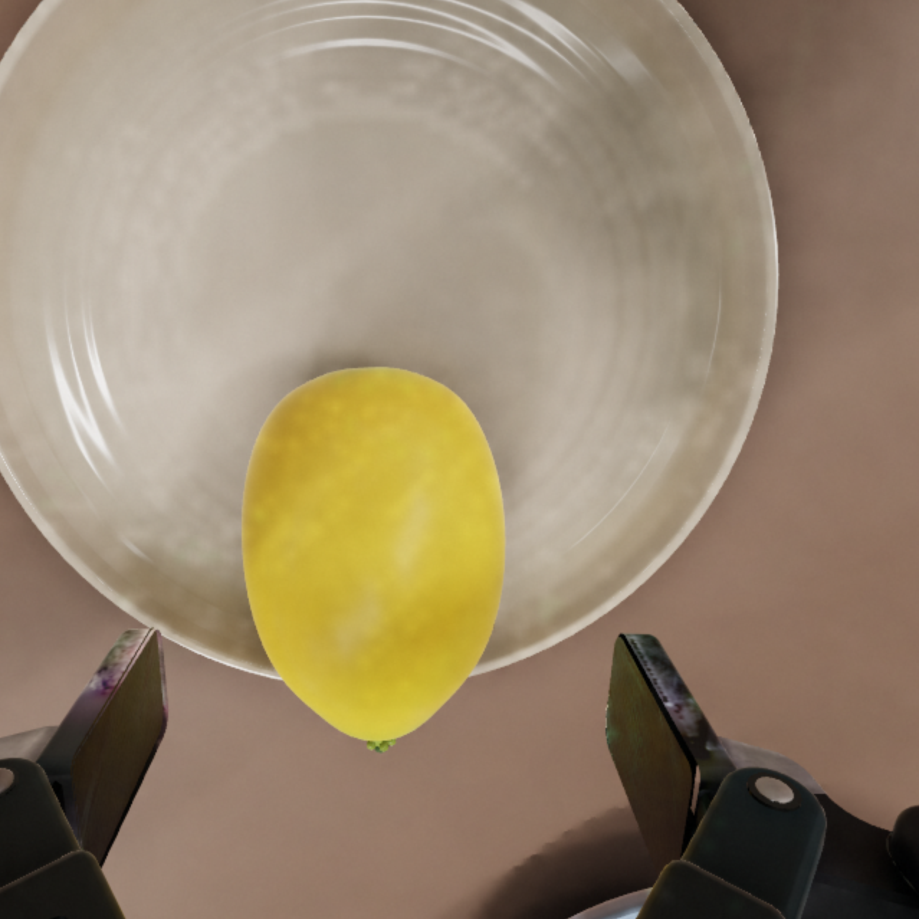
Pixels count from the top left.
Prompt: To pick up the yellow lemon, how wide is it across?
A) 84 mm
B) 58 mm
C) 41 mm
D) 120 mm
Response: B

Prompt: Give me the longest visible dimension of the yellow lemon.
A) 89 mm
B) 137 mm
Response: A

Prompt: Range to the yellow lemon?
A) 87 mm
B) 247 mm
C) 147 mm
Response: C

